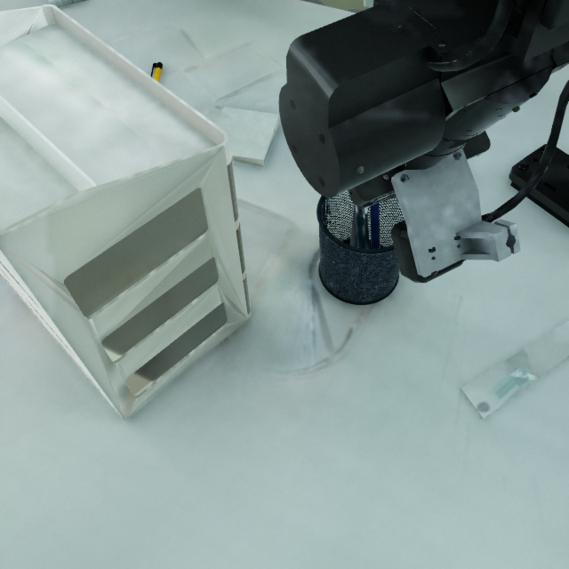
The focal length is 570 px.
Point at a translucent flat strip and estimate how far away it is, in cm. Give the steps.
Pixel: (497, 387)
Edges: (514, 354), (532, 382)
Span in pixels = sqrt((532 - 514)^2 + (382 - 354)^2) = 33 px
Physical span ≈ 2.8 cm
Depth = focal length * physical span / span in pixels = 570 * 2.8 / 33 = 48.4 cm
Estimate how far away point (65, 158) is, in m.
0.33
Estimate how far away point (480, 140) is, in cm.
37.8
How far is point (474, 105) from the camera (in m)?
0.27
